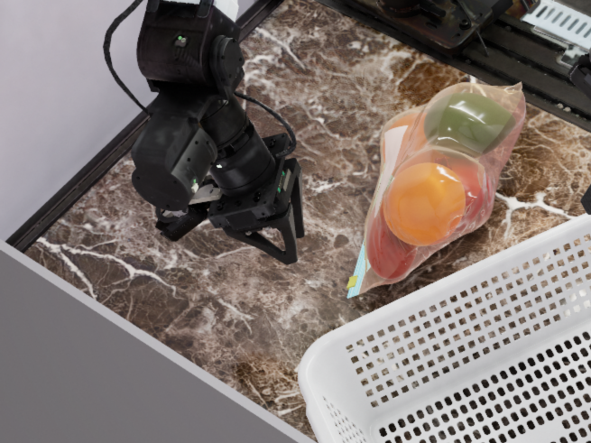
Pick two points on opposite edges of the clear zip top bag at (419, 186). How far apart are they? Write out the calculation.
True size ≈ 11.6 cm
Edges: (379, 177), (493, 203)
Apparent size = √((493 - 379)² + (203 - 177)²) = 117 px
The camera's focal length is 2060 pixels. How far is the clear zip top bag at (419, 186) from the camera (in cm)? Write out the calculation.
Distance from the camera = focal length × true size / apparent size = 2060 × 11.6 / 117 = 204.2 cm
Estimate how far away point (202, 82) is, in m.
1.799
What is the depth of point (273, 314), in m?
2.032
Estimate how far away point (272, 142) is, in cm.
193.7
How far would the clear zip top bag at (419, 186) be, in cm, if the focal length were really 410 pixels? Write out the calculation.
Distance from the camera = focal length × true size / apparent size = 410 × 11.6 / 117 = 40.6 cm
